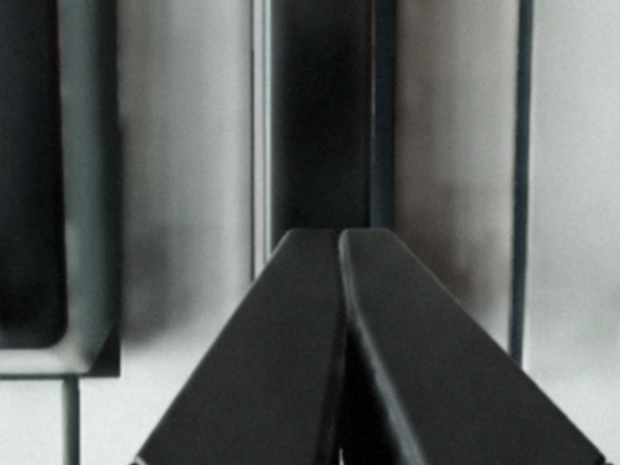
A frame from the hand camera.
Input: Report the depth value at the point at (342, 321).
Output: Approximately 8 cm.
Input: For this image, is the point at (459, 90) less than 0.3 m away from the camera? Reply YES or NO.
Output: YES.
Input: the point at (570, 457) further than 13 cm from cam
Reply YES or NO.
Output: NO.
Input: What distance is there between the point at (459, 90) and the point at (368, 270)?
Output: Approximately 4 cm.
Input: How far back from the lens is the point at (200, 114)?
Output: Approximately 12 cm.
